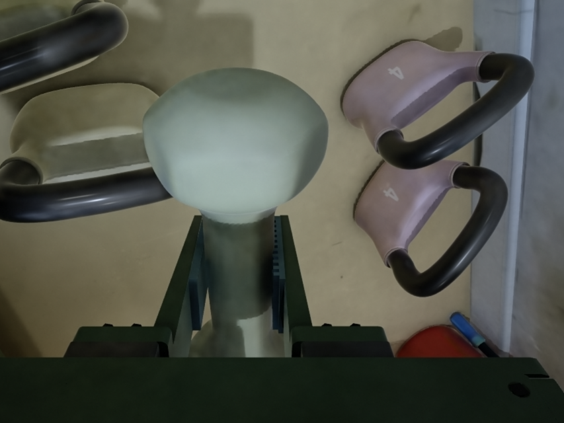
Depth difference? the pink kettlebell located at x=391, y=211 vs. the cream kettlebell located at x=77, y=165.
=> 0.203 meters
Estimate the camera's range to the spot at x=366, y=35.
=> 0.540 meters
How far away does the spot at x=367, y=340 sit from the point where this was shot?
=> 0.129 meters
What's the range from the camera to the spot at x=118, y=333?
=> 0.129 meters
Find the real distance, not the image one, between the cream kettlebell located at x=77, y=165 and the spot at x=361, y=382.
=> 0.336 meters
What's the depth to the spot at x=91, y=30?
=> 0.280 meters
